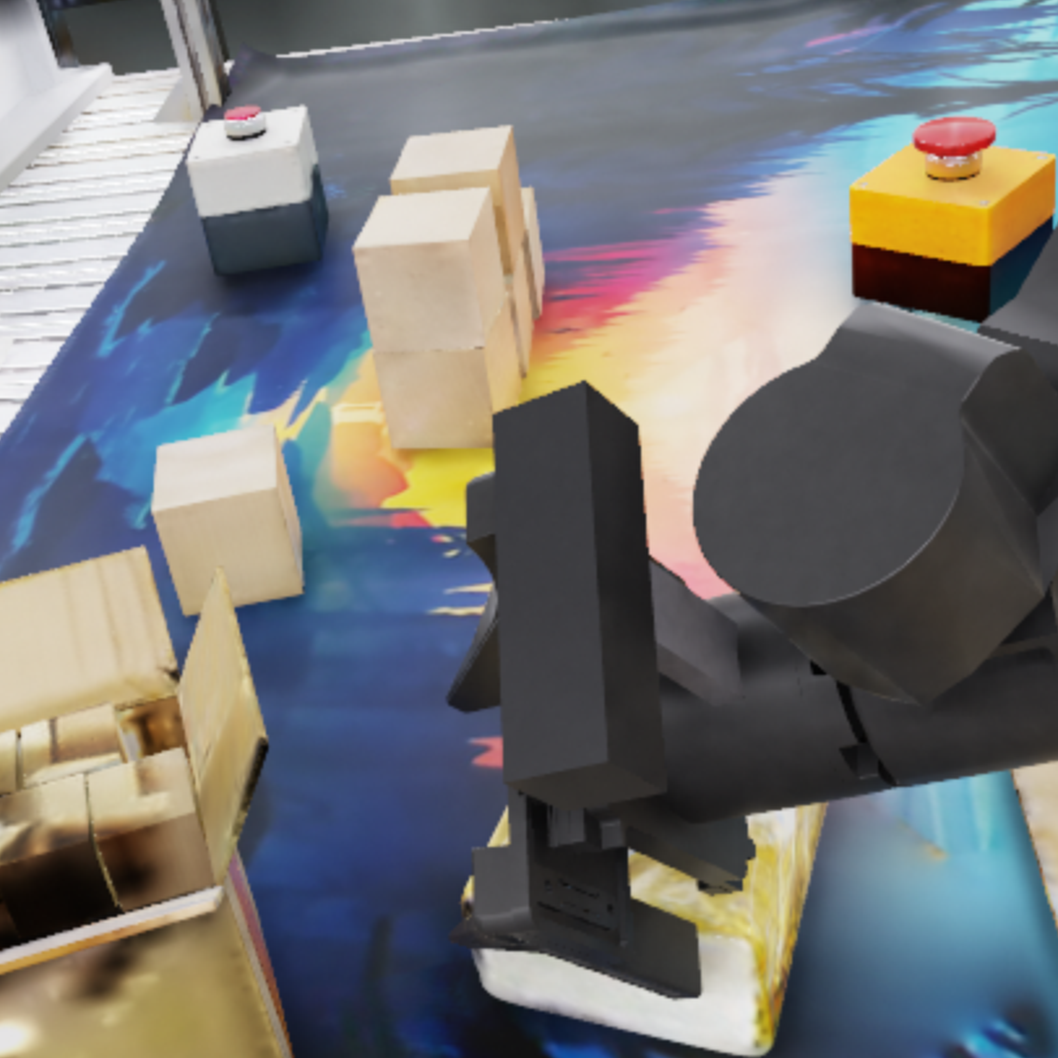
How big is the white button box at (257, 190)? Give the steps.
True span ≈ 10.5 cm
Edges: (241, 106), (273, 267)
Span in the image = √((273 - 241)² + (267 - 106)²) = 164 px
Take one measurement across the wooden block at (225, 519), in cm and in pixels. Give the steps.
True span ≈ 8.2 cm
Edges: (209, 435), (243, 604)
Span in the image = √((243 - 209)² + (604 - 435)²) = 172 px
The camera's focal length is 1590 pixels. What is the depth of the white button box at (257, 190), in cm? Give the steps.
Depth = focal length × true span / span in the image = 1590 × 10.5 / 164 = 101.8 cm
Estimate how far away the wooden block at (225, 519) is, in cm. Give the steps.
Depth = focal length × true span / span in the image = 1590 × 8.2 / 172 = 75.8 cm
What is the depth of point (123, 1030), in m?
0.45
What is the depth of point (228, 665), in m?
0.46
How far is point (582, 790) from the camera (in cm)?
33.6
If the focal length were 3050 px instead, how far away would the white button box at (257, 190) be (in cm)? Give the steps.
Depth = focal length × true span / span in the image = 3050 × 10.5 / 164 = 195.3 cm
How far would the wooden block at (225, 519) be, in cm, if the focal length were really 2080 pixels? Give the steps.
Depth = focal length × true span / span in the image = 2080 × 8.2 / 172 = 99.2 cm
